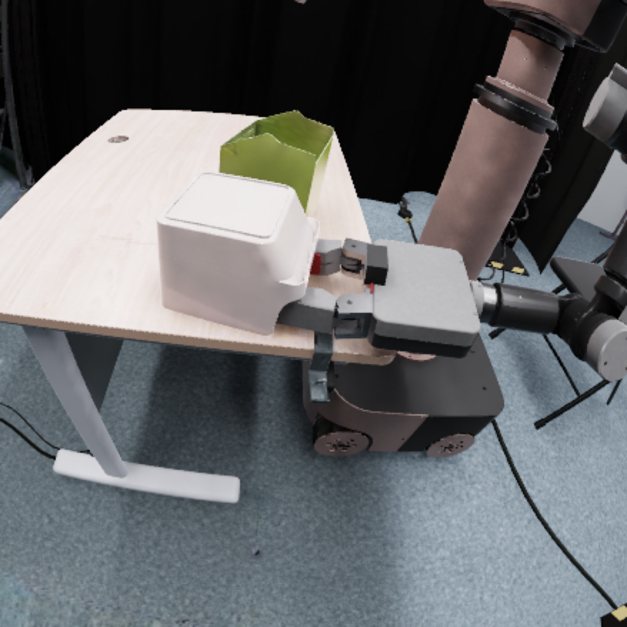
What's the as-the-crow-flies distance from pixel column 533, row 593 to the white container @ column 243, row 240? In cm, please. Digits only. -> 117.1
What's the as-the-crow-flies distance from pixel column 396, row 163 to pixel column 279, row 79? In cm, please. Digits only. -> 75.5
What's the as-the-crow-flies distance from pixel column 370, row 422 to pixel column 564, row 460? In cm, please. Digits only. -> 86.4
